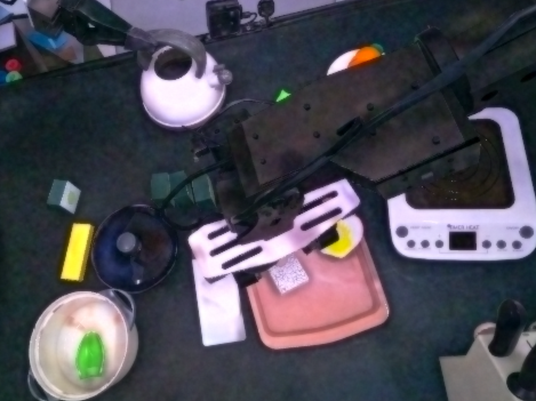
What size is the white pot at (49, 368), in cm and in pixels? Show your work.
Real size ~ 12.2 cm
Edges: (29, 347), (138, 342)
Apparent size = sqrt((138 - 29)**2 + (347 - 342)**2) = 109 px
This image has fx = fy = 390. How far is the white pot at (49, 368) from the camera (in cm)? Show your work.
Depth = focal length * real size / apparent size = 390 * 12.2 / 109 = 43.7 cm
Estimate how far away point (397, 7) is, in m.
0.573
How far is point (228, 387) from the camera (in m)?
0.450
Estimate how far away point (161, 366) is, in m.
0.470
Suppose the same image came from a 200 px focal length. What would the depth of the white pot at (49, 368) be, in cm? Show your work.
Depth = focal length * real size / apparent size = 200 * 12.2 / 109 = 22.4 cm
